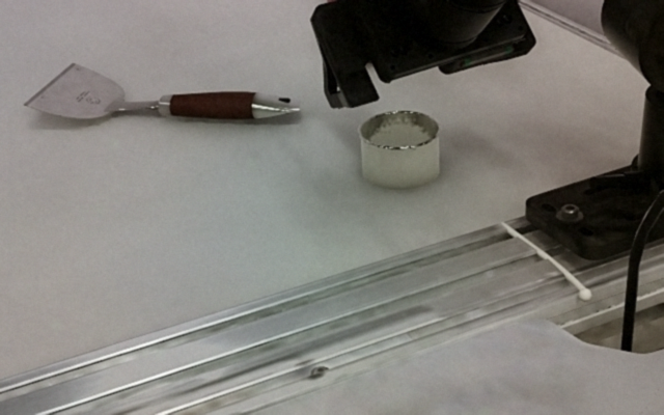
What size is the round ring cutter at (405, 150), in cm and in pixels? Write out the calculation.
Actual size ~ 5.5 cm
Edge pixels: (361, 150), (438, 150)
Size in the image = 438 - 361 = 77 px
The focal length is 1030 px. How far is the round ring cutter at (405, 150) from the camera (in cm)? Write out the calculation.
Distance from the camera = focal length * actual size / size in the image = 1030 * 5.5 / 77 = 73.6 cm
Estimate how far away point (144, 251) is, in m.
0.682
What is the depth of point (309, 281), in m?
0.640
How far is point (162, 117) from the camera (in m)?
0.862
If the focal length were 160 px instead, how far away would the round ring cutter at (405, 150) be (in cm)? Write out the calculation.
Distance from the camera = focal length * actual size / size in the image = 160 * 5.5 / 77 = 11.4 cm
